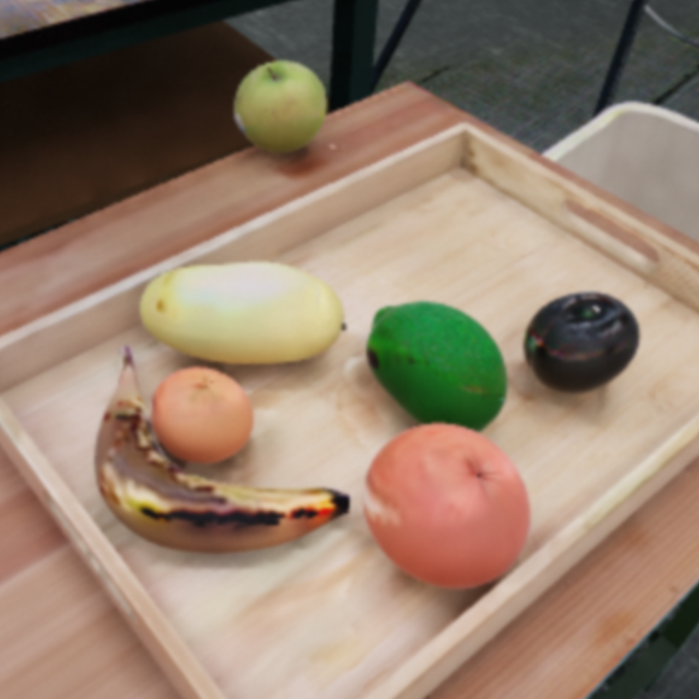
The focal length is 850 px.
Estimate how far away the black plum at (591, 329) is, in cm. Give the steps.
Real span ~ 6.2 cm
Opposite edges: (540, 381), (620, 301)
Span in the image = sqrt((620 - 540)**2 + (381 - 301)**2) = 113 px
Distance = focal length * real span / span in the image = 850 * 6.2 / 113 = 46.6 cm
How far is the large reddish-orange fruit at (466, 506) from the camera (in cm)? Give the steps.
Real span ~ 7.5 cm
Opposite edges: (363, 506), (530, 506)
Span in the image = 530 - 363 = 167 px
Distance = focal length * real span / span in the image = 850 * 7.5 / 167 = 38.2 cm
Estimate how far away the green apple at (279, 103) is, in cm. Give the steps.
Real span ~ 6.9 cm
Opposite edges: (279, 60), (279, 151)
Span in the image = 151 - 60 = 91 px
Distance = focal length * real span / span in the image = 850 * 6.9 / 91 = 64.5 cm
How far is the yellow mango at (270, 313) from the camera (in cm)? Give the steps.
Real span ~ 11.7 cm
Opposite edges: (140, 313), (344, 313)
Span in the image = 344 - 140 = 204 px
Distance = focal length * real span / span in the image = 850 * 11.7 / 204 = 48.8 cm
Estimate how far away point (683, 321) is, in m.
0.548
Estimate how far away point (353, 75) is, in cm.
84.4
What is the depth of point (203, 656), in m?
0.384
